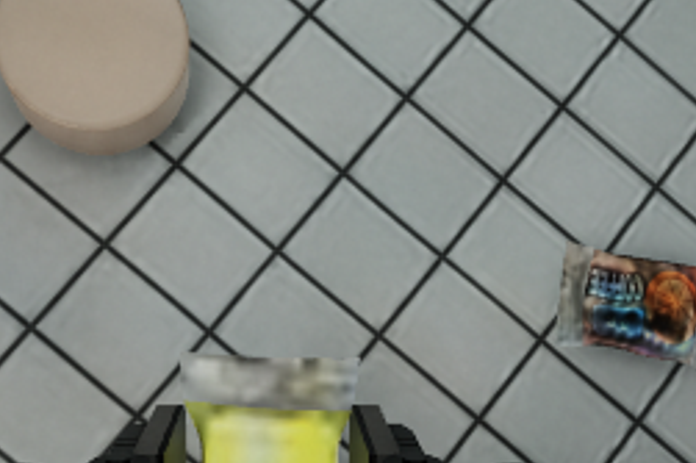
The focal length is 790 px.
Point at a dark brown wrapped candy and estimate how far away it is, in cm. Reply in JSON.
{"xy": [614, 311], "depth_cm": 28.7}
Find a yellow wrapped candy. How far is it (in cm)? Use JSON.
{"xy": [275, 403], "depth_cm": 19.2}
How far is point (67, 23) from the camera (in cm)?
25.6
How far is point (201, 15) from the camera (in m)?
0.288
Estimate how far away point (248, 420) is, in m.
0.190
